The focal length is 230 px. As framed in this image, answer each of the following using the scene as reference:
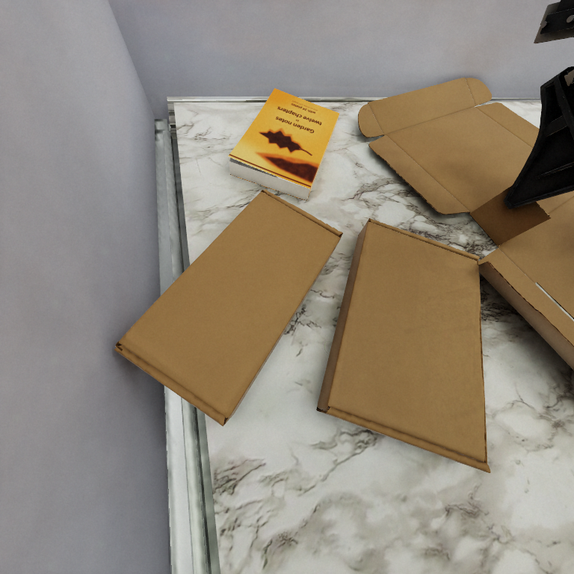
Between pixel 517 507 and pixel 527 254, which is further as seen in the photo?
pixel 527 254

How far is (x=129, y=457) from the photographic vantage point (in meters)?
0.162

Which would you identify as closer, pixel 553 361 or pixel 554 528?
pixel 554 528

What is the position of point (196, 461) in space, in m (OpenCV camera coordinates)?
(-0.075, 0.145, 0.192)

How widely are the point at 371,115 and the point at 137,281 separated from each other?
420 mm

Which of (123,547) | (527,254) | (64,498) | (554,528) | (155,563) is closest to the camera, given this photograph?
(64,498)

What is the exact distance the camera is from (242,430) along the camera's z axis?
0.192 metres

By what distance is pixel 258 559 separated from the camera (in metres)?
0.163

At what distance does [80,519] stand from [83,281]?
0.126m

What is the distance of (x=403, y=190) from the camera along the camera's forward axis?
336 mm

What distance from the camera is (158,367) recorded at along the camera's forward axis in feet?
0.510

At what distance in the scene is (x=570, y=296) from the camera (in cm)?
29.4

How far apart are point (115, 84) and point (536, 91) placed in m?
0.837

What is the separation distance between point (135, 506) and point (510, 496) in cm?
29.8

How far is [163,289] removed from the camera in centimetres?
27.8

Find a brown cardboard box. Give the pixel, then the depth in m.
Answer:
(187, 343), 0.164 m

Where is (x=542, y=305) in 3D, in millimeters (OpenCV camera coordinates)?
(309, 22, 280)

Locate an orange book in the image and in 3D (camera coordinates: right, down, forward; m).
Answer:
[273, 140], at (-0.019, -0.197, 0.311)

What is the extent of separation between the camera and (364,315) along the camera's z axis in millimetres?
212
